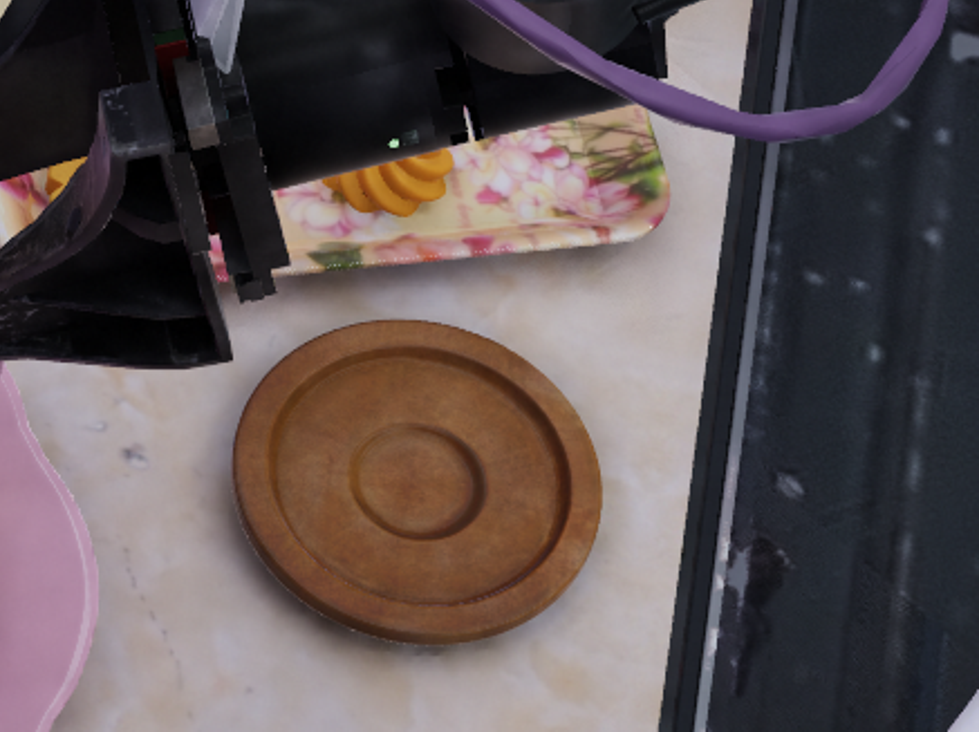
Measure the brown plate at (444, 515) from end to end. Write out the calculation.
Physical span ≈ 11.2 cm
Endpoints: (230, 482), (602, 482)
Apparent span = 602 − 230 = 372 px
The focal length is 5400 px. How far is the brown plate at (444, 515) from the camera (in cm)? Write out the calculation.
Depth = focal length × physical span / apparent span = 5400 × 11.2 / 372 = 162.6 cm
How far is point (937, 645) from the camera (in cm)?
161.1
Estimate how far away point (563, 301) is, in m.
1.662
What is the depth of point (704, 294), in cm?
167.1
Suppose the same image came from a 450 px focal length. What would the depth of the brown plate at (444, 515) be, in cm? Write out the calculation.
Depth = focal length × physical span / apparent span = 450 × 11.2 / 372 = 13.5 cm
